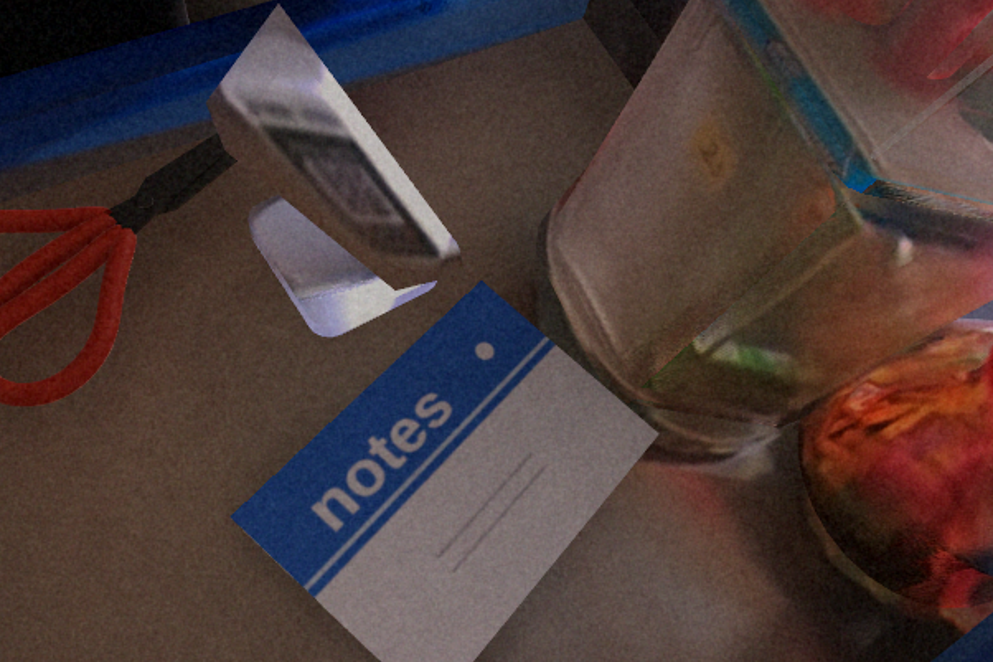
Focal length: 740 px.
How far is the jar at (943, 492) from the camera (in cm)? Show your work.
True size ≈ 13.0 cm
Edges: (890, 356), (986, 602)
Size in pixels = √((986 - 890)² + (602 - 356)²) = 264 px
Depth = focal length × true size / size in pixels = 740 × 13.0 / 264 = 36.4 cm
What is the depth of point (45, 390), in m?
0.359
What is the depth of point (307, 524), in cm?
36.4
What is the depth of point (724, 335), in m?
0.364
